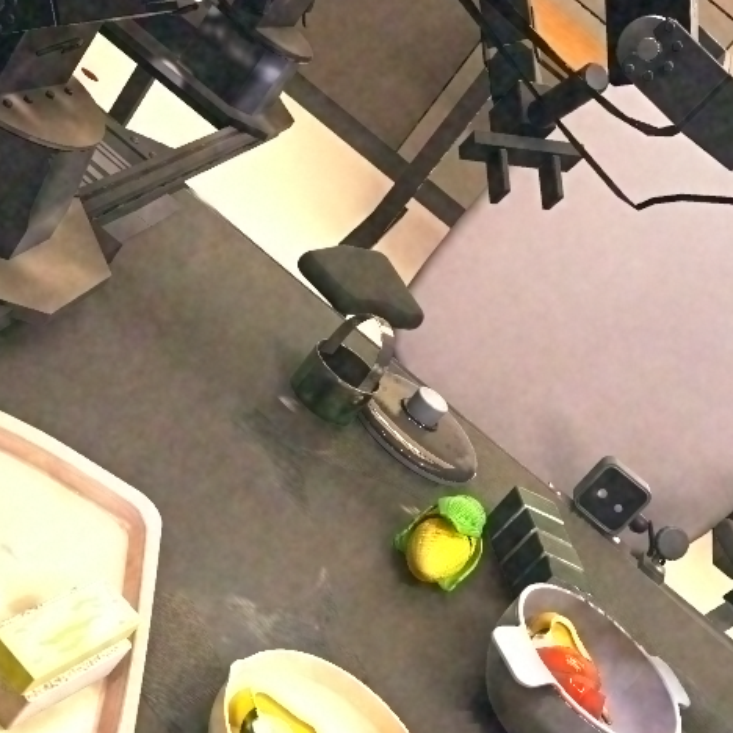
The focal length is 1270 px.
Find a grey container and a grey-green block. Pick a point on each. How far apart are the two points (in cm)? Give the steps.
Grey container: at (509, 677), depth: about 70.0 cm
Grey-green block: at (570, 558), depth: about 84.2 cm
Offset in the image plane: about 9.1 cm
Depth offset = 84.2 - 70.0 = 14.2 cm
Straight-line distance = sqrt(offset in the image plane^2 + depth offset^2) = sqrt(9.1^2 + 14.2^2) = 16.9 cm
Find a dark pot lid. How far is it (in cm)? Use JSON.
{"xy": [406, 434], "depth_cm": 89.0}
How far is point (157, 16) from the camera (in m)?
1.130
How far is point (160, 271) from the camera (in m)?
0.878
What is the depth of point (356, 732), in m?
0.619
